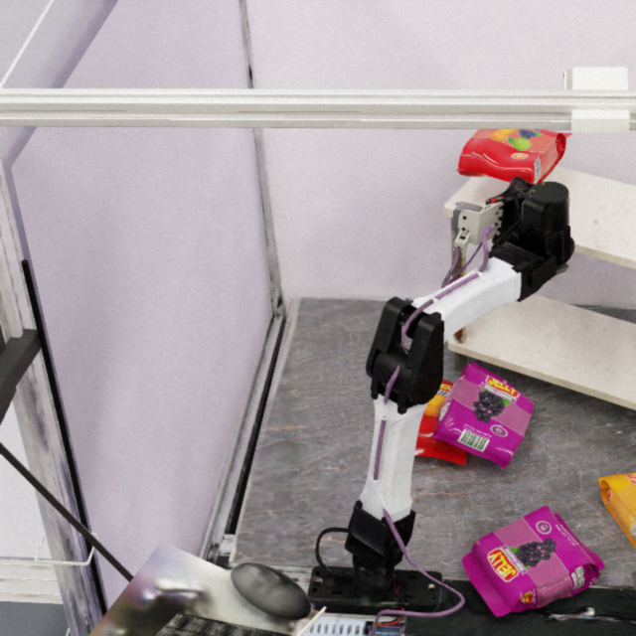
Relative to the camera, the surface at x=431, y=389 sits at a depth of two hundred sixteen centimetres.
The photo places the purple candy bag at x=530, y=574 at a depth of two hundred thirty centimetres.
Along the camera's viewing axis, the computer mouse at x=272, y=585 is one hundred eighty-nine centimetres out.
